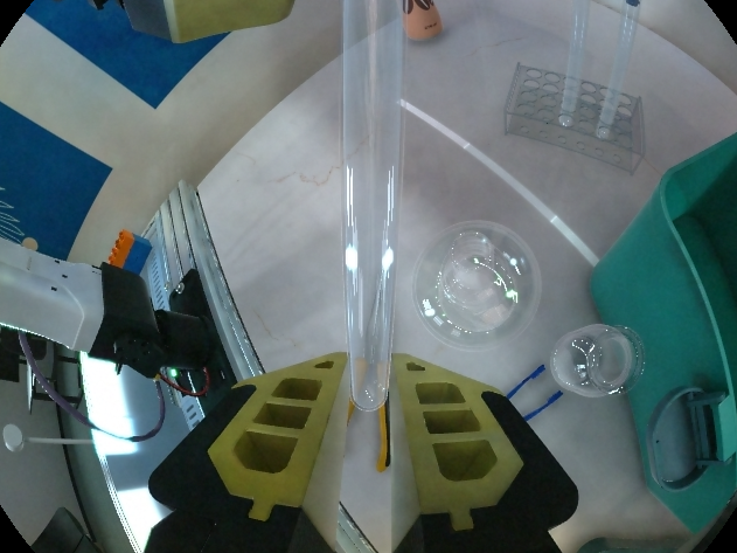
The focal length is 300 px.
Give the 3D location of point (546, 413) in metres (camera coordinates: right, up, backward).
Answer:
(0.127, -0.098, -0.173)

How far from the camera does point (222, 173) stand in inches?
15.36

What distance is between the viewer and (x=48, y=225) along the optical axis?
0.307m

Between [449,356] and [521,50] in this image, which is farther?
[521,50]

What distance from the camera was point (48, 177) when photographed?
26.2cm

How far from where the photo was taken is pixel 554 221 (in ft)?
0.673

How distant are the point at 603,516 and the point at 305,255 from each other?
0.356 meters

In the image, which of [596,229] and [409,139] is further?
[409,139]

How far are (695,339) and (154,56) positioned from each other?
591 mm

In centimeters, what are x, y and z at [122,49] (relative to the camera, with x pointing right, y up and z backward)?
(-34.1, 31.3, -22.5)

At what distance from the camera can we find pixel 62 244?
0.350 metres

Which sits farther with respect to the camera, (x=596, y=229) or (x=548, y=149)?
(x=548, y=149)

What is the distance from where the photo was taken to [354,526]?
214 millimetres

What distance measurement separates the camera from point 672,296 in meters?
0.081

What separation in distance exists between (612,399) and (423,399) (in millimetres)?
191

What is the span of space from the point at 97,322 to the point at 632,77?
1.912 ft

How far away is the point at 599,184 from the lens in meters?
0.195
